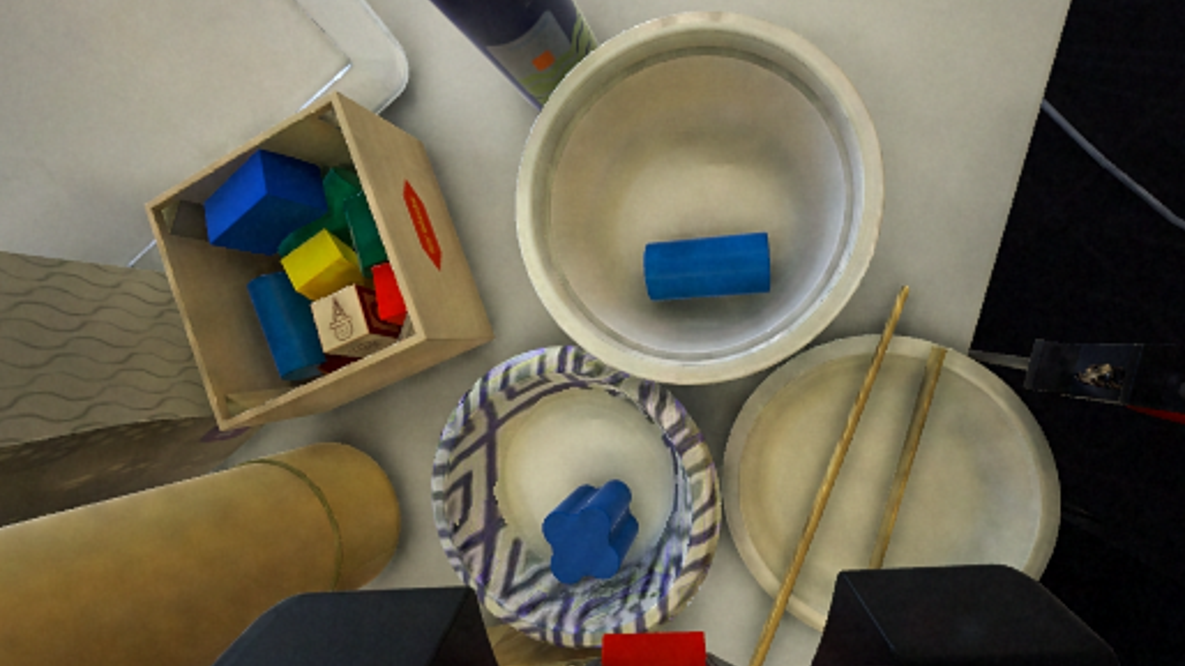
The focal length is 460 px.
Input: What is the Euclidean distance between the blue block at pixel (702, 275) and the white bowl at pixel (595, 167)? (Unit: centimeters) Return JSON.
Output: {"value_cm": 8}
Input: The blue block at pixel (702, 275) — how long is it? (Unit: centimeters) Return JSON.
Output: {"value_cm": 6}
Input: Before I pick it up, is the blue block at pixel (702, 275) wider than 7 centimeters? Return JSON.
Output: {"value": false}
